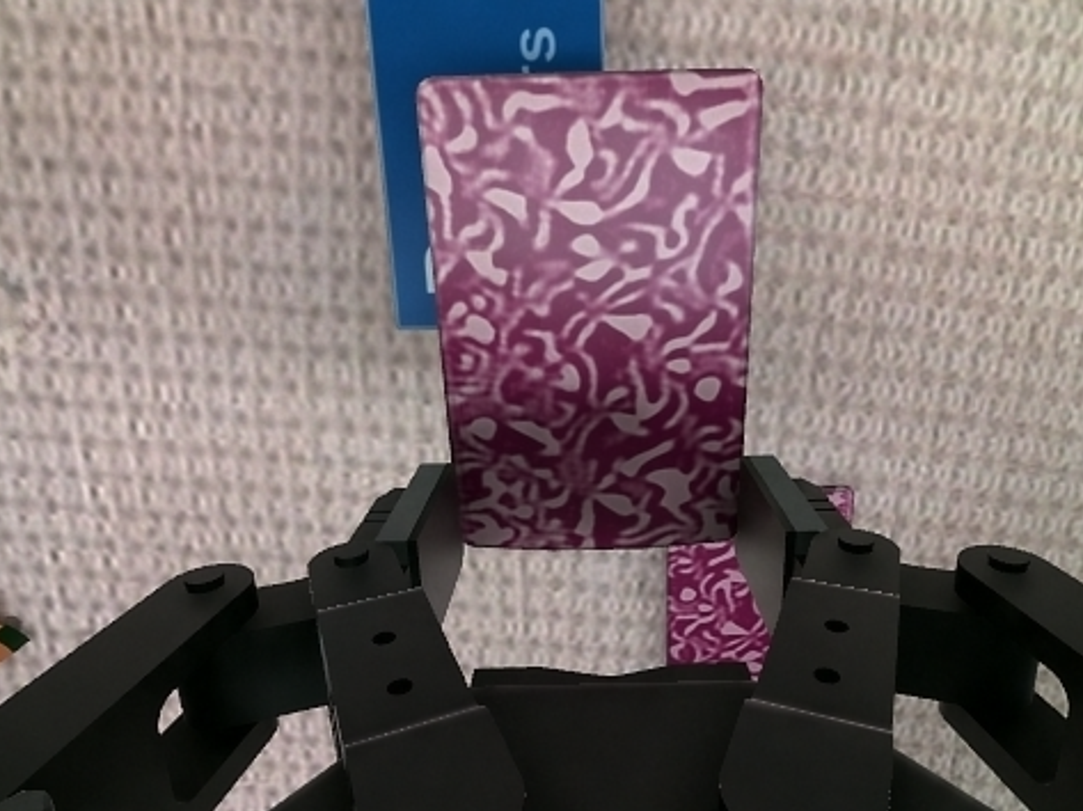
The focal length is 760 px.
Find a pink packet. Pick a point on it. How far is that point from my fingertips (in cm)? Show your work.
Where the fingertips would meet: pixel (598, 509), depth ≈ 15.2 cm
Pink packet: pixel (587, 202), depth ≈ 12.8 cm
Forward = object depth - fingertip depth = 12.8 - 15.2 = -2.4 cm
Right of the fingertips ≈ -0.2 cm
Down from the fingertips ≈ -5.4 cm
Total distance = √(forward² + right² + down²) = √((-2.4)² + (-0.2)² + (-5.4)²) = 5.9 cm
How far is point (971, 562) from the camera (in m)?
0.103
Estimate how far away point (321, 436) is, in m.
0.233
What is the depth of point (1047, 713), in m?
0.103
